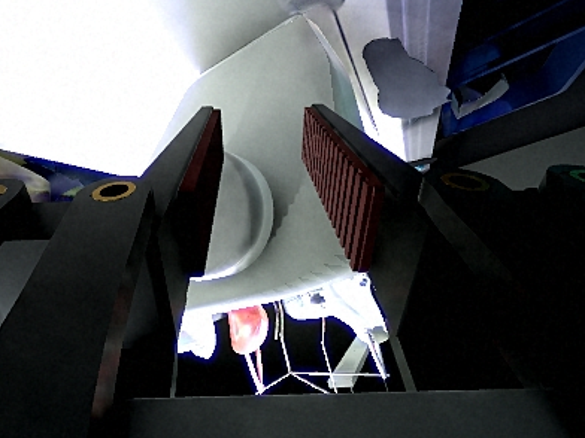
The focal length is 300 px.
- the spot at (242, 75) range from camera: 239 millimetres
- range offset the spot at (330, 90) behind the spot at (21, 230): 154 millimetres
- front-most of the spot at (291, 234), the spot at (517, 97): the spot at (291, 234)
- nearer to lens (the spot at (348, 137) / the spot at (241, 407)): the spot at (241, 407)
